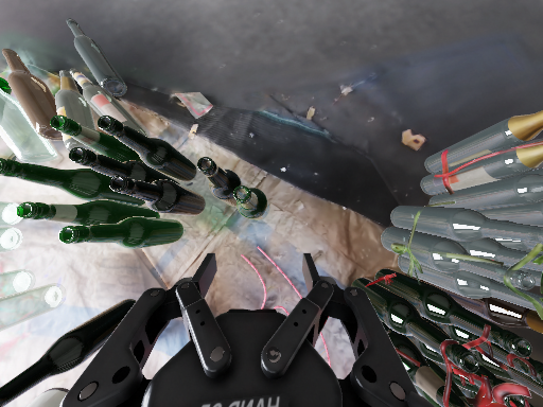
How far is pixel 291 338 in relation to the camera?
0.262 feet

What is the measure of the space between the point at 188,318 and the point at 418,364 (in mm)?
403

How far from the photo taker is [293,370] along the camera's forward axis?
0.073 m

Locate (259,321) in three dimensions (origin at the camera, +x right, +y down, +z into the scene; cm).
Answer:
(-0.7, 6.8, 9.4)

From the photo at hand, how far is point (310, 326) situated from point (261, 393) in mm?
35

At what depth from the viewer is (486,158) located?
14.52 inches

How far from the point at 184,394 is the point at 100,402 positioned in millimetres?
32

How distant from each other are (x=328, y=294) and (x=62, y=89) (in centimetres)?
83.8

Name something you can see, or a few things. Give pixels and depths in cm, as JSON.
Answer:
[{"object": "brown bottle", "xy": [38, 95], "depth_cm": 46.1}, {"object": "green glass bottle", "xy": [260, 210], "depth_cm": 34.0}]

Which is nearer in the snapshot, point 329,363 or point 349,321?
point 349,321

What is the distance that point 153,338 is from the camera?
10.4cm

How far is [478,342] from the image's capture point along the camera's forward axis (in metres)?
0.242

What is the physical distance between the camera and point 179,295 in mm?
108

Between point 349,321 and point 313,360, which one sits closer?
point 313,360

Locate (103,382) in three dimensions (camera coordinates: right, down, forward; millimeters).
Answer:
(-70, 75, 68)

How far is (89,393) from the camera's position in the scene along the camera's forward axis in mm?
65

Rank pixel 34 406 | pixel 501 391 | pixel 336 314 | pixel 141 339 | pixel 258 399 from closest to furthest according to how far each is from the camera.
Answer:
pixel 258 399 < pixel 141 339 < pixel 336 314 < pixel 501 391 < pixel 34 406

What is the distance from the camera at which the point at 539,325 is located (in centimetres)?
28.0
